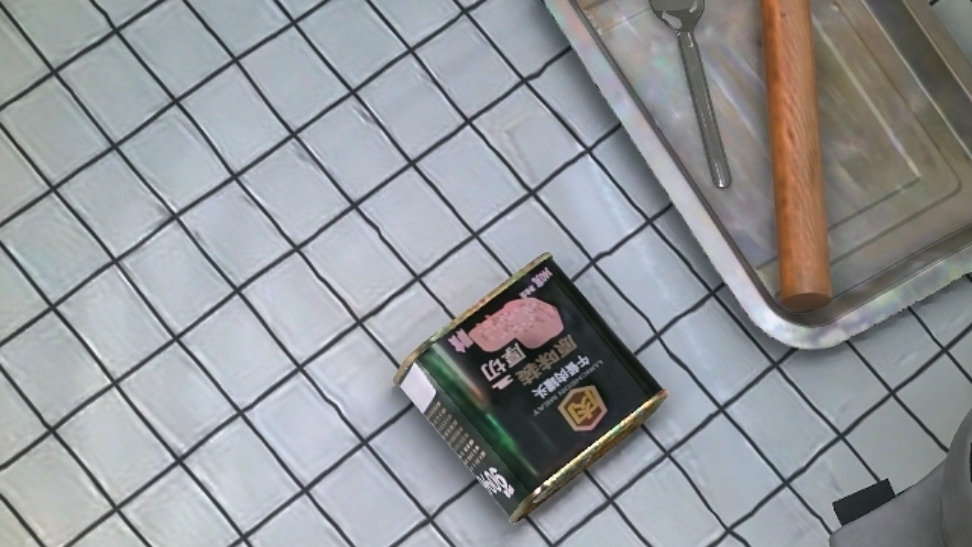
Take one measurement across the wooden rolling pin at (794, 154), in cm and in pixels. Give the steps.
Actual size ≈ 2.5 cm
Edges: (771, 156), (821, 152)
Size in pixels = √((821 − 771)² + (156 − 152)²) = 50 px
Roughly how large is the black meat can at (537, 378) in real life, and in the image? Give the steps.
Actual size ≈ 9.3 cm
Edges: (453, 449), (605, 322)
Size in pixels = √((605 − 453)² + (449 − 322)²) = 198 px
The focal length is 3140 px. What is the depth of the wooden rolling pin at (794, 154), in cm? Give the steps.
Depth = focal length × actual size / size in pixels = 3140 × 2.5 / 50 = 157.0 cm
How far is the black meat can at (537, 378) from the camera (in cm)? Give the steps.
Depth = focal length × actual size / size in pixels = 3140 × 9.3 / 198 = 147.5 cm
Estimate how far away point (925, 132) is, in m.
1.597
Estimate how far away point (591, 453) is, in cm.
148.8
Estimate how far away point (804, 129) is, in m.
1.554
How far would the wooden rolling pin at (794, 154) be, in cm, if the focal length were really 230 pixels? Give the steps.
Depth = focal length × actual size / size in pixels = 230 × 2.5 / 50 = 11.5 cm
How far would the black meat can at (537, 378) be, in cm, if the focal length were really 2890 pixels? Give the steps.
Depth = focal length × actual size / size in pixels = 2890 × 9.3 / 198 = 135.7 cm
